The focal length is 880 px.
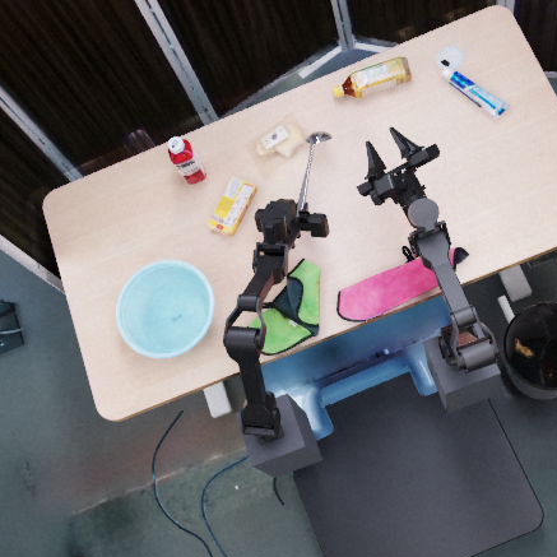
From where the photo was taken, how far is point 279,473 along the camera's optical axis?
2.359m

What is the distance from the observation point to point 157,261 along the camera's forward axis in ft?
7.389

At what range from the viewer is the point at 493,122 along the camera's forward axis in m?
2.292

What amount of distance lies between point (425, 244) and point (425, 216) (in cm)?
9.3

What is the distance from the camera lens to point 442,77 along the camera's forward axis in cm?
234.5

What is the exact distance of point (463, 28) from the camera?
2.395 metres

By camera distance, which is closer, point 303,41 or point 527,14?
point 527,14

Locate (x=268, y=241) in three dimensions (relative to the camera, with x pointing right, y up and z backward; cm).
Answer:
(-2.4, 8.6, -204.8)

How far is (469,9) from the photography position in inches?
108.29

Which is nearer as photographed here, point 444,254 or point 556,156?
point 444,254

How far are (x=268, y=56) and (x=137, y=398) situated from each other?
53.41 inches

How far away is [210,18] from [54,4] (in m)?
0.519

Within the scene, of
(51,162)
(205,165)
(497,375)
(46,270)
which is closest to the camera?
(497,375)

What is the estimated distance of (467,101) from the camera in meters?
2.326

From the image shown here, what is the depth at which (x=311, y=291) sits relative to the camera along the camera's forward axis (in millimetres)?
2210

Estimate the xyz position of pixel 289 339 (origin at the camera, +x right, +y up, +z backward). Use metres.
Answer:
(0.029, -0.154, -2.203)

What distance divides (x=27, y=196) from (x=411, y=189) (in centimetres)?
134.4
